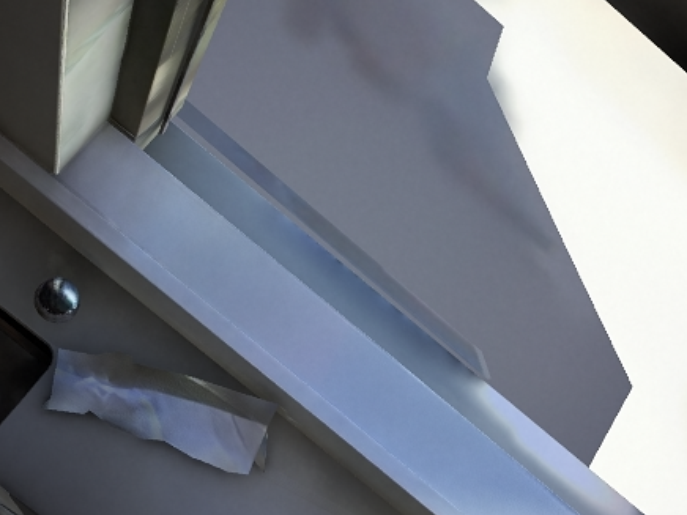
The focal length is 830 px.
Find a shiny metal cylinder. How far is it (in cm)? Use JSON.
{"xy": [60, 300], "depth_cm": 83.4}
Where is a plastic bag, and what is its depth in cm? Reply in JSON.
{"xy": [164, 399], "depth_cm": 86.3}
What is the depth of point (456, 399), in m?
1.02
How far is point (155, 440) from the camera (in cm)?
89.3
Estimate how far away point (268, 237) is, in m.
0.99
